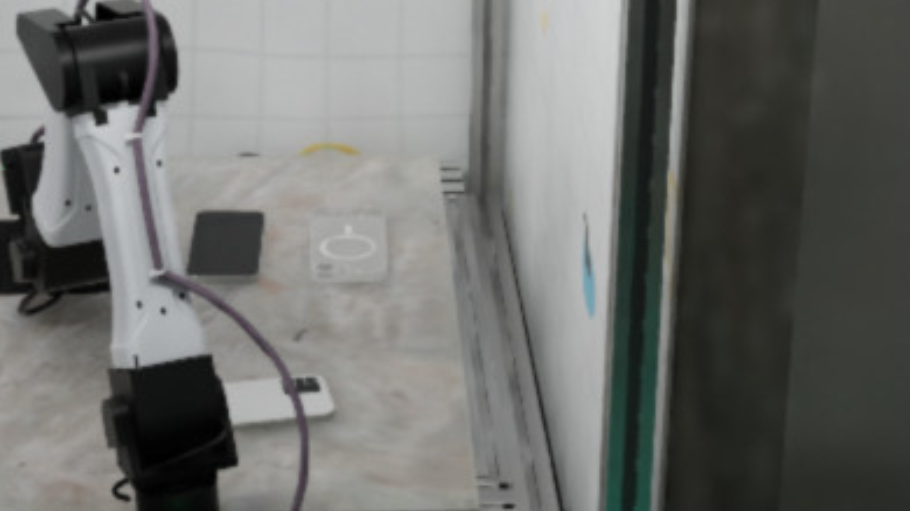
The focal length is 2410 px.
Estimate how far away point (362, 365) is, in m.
2.148
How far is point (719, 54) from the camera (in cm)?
242.2
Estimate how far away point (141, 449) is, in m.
1.787
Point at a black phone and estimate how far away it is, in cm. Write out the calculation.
Pixel: (222, 243)
Endpoints: (189, 247), (263, 247)
Apparent size = 263 − 189 = 74 px
Real size ≈ 7.2 cm
Depth = focal length × real size / apparent size = 2410 × 7.2 / 74 = 234.5 cm
